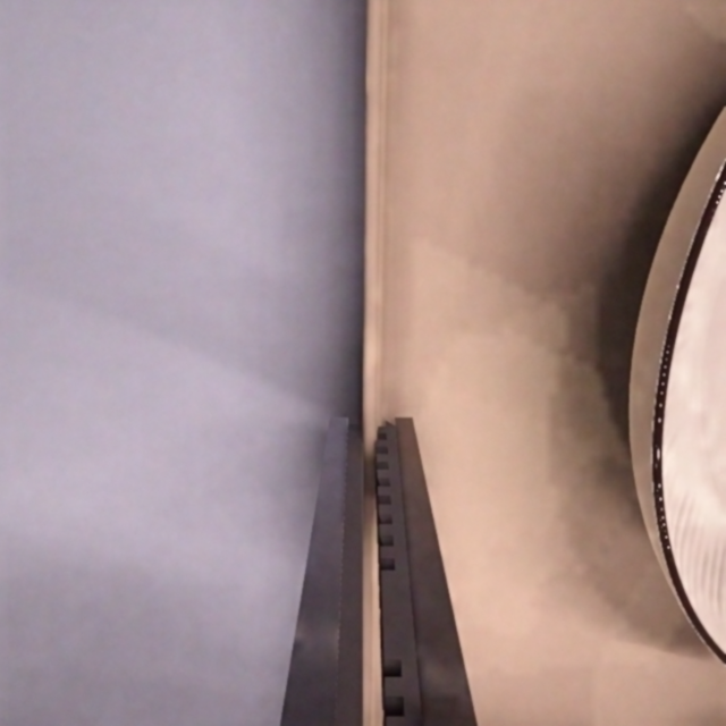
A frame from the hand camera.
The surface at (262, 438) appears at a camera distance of 0.114 m.
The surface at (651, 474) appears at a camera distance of 0.084 m.
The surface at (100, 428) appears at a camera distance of 0.106 m.
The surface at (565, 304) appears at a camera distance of 0.107 m.
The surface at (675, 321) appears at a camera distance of 0.076 m.
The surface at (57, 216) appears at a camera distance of 0.094 m.
